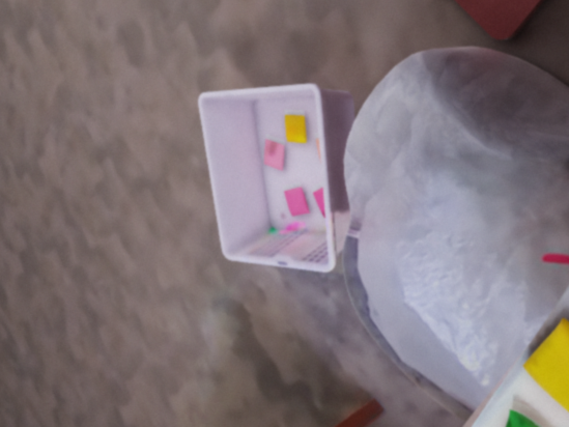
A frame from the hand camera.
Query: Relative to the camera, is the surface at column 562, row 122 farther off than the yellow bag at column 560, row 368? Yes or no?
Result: Yes
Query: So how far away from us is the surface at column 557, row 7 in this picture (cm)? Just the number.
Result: 108.8
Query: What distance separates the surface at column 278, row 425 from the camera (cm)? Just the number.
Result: 187.8
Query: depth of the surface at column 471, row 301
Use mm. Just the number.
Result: 983
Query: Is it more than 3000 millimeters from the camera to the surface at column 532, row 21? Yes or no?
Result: No
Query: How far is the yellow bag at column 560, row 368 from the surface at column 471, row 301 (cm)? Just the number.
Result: 59.2
